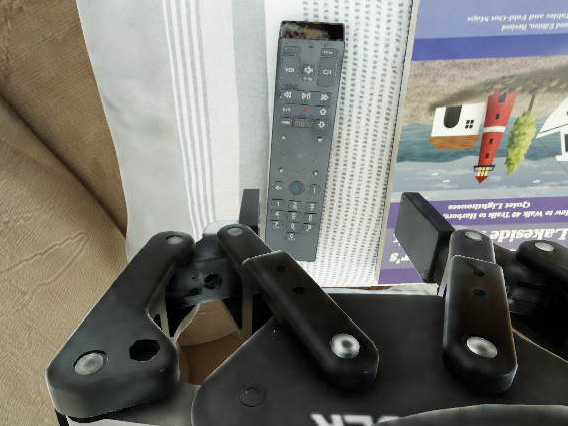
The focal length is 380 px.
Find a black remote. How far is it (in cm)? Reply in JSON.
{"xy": [296, 167], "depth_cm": 28.3}
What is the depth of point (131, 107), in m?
0.323
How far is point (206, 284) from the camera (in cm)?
12.1
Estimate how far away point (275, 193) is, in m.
0.294
